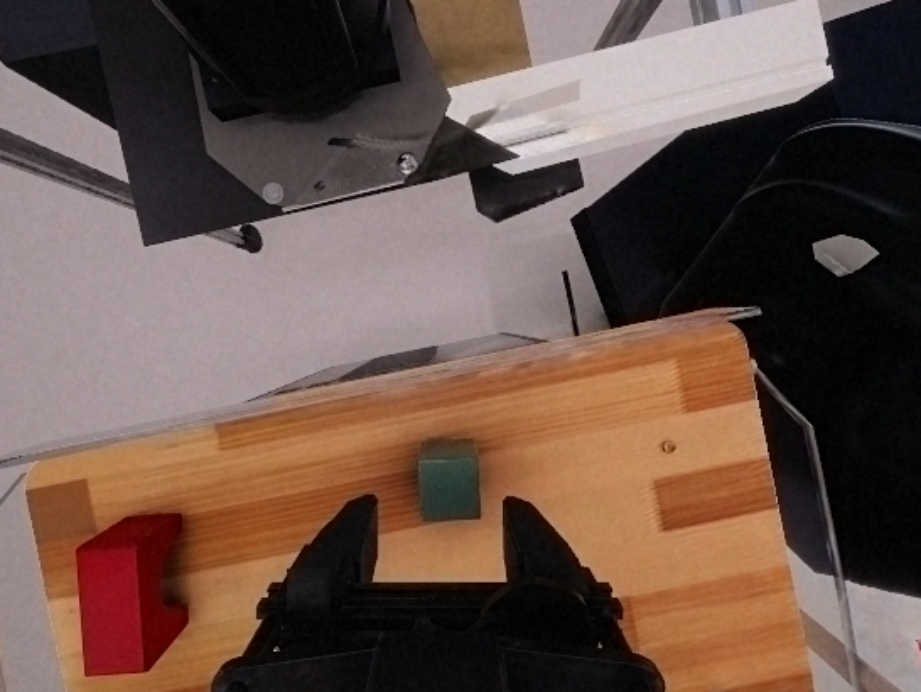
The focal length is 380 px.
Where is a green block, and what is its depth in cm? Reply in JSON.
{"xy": [444, 478], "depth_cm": 17.7}
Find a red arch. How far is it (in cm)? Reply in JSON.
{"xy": [120, 584], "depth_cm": 17.5}
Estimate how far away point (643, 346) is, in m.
0.206
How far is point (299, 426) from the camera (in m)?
0.206
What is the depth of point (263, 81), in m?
0.153
